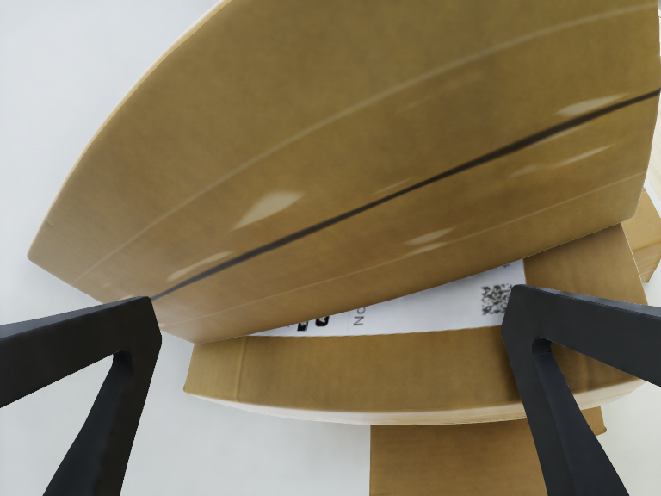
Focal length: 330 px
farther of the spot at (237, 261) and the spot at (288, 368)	spot at (288, 368)
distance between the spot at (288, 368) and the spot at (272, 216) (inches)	2.8
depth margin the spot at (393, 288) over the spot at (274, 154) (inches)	1.7
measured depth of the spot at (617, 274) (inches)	2.8
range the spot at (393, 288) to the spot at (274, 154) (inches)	2.4
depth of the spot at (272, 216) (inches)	2.9
